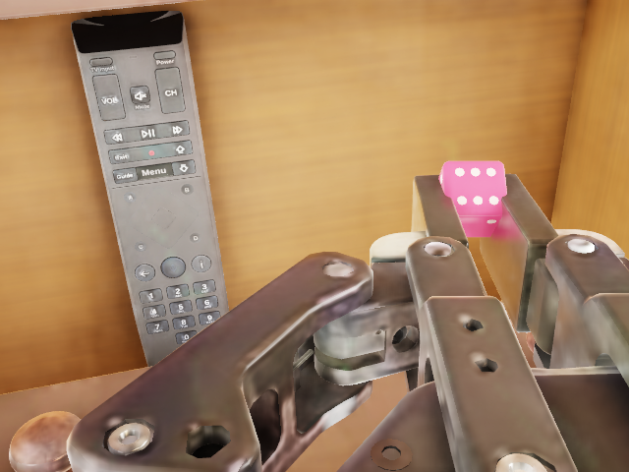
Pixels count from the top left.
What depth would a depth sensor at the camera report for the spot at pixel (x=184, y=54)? 29 centimeters from the camera.
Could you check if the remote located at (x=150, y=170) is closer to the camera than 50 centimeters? yes
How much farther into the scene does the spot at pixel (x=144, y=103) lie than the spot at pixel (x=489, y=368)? 20 centimeters more distance.
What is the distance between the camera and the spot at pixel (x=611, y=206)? The depth is 34 centimeters.
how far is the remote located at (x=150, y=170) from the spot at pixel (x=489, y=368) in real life It's about 24 centimeters.
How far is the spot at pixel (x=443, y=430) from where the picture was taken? The camera is 8 centimeters from the spot at pixel (x=443, y=430).
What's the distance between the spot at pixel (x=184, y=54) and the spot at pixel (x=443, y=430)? approx 24 centimeters
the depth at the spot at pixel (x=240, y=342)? 10 centimeters.
